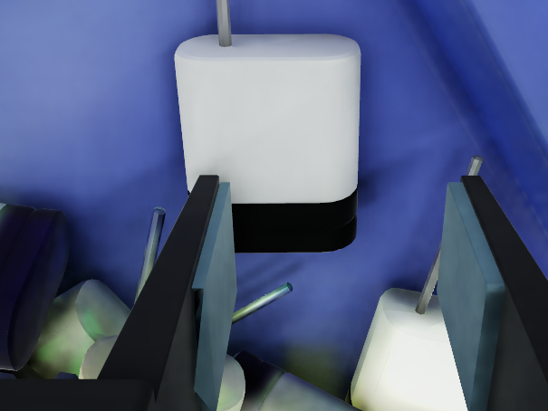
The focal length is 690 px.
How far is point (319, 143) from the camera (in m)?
0.147
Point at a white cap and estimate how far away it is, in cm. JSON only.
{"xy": [303, 85], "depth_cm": 14.1}
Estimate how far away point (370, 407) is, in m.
0.183
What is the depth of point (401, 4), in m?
0.152
